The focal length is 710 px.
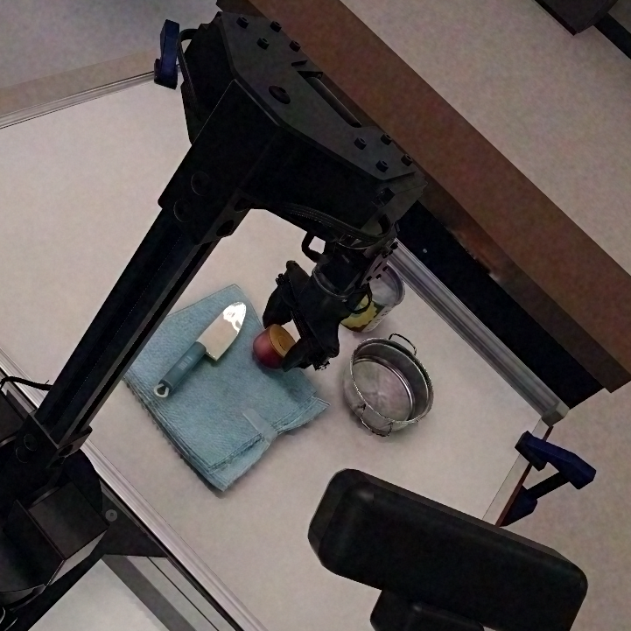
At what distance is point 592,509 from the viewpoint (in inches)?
73.98

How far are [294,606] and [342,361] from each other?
0.837ft

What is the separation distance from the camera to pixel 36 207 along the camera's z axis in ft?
2.16

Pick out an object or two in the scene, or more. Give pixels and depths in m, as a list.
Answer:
- blue handled utensil (221, 336): 0.653 m
- silver pot (375, 373): 0.740 m

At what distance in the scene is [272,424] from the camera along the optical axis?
24.62 inches

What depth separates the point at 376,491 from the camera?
20.0cm

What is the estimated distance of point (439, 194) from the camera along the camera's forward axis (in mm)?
797

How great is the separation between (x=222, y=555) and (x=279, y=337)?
7.96 inches

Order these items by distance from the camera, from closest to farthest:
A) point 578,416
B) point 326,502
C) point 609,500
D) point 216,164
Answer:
point 326,502
point 216,164
point 609,500
point 578,416

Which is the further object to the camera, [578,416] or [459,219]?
[578,416]

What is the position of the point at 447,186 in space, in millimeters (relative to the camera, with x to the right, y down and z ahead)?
(149, -145, 795)

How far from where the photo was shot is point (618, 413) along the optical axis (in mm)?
2176

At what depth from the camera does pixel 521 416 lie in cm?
81.4

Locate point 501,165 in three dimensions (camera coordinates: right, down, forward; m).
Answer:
(0.233, -0.187, 0.884)

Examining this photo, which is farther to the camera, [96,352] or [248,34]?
[96,352]

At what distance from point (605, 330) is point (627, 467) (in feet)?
4.79

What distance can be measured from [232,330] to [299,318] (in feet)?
0.24

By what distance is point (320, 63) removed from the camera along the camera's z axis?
816mm
